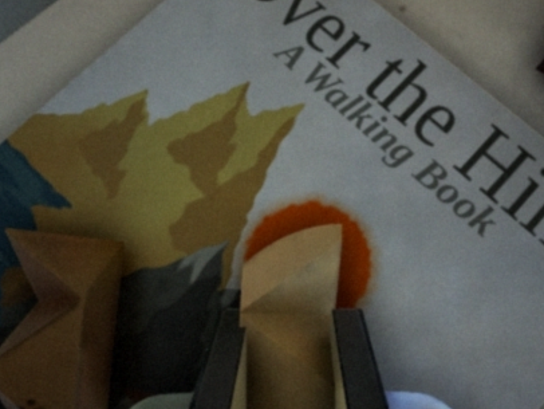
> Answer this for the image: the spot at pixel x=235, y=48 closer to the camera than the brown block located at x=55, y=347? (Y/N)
N.
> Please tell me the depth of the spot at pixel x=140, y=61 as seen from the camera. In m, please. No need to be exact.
About 0.15 m.
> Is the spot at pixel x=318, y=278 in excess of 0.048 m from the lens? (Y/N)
Y.
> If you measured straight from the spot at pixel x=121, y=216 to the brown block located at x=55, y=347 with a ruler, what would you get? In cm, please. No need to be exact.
About 4 cm.
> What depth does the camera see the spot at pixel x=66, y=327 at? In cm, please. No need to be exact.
About 11 cm.
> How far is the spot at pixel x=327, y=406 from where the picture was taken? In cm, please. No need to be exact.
About 10 cm.
